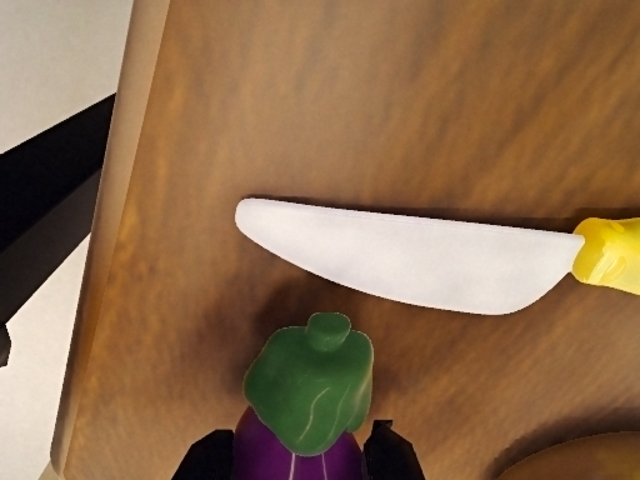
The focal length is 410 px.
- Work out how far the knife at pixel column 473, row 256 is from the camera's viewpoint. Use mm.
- 90 mm.
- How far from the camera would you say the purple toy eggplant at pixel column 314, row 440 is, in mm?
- 79 mm.
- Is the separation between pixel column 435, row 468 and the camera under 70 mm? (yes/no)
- No.
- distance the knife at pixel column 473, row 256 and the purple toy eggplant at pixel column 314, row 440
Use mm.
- 51 mm.
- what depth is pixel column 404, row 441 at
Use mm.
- 98 mm.
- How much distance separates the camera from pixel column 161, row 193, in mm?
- 89 mm.
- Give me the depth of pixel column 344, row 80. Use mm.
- 77 mm.
